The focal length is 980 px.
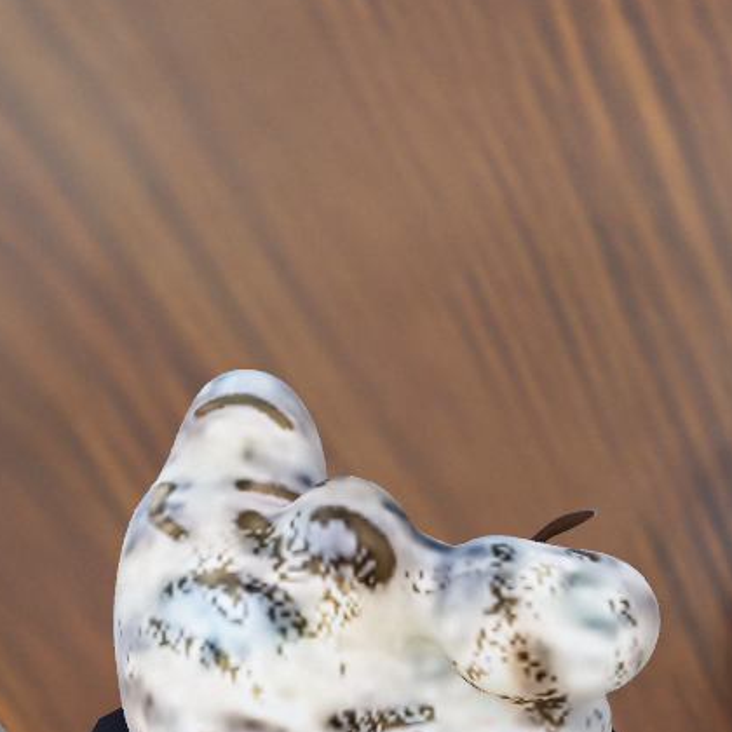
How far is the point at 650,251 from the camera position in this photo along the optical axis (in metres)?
0.173

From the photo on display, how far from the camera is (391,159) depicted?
0.166m

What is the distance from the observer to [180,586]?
0.270 feet

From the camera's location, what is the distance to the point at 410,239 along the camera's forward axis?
0.171 metres

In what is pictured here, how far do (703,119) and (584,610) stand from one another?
0.358 ft

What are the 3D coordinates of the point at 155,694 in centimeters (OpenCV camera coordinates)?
(-1.8, 2.8, 8.1)

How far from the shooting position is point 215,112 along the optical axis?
0.163 meters

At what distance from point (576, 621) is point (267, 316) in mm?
103

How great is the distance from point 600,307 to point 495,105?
3.9 cm

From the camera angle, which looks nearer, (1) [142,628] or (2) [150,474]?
(1) [142,628]

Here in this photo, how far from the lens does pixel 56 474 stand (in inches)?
7.19

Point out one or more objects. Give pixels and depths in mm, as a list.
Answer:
- spotted white toy (246, 609): 80 mm

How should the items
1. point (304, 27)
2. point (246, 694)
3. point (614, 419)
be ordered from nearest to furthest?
point (246, 694), point (304, 27), point (614, 419)

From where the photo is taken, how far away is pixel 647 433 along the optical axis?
7.23 inches

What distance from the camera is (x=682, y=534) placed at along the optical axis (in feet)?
0.626

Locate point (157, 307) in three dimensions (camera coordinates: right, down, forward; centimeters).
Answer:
(-3.7, -1.0, 17.3)

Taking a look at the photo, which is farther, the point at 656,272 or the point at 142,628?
the point at 656,272

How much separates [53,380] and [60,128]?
0.147 feet
